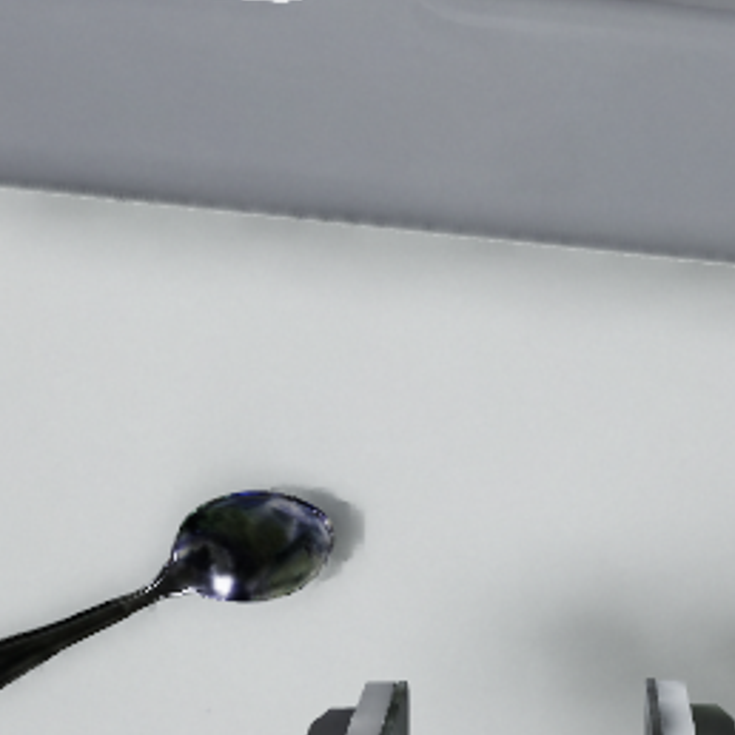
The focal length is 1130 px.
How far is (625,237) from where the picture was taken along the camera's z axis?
15.6cm

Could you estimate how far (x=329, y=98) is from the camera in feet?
0.512

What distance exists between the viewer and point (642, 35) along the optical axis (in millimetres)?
145

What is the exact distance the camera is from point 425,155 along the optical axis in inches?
6.15

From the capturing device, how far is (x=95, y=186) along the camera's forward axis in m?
0.169

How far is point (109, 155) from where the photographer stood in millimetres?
165

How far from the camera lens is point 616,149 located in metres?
0.151
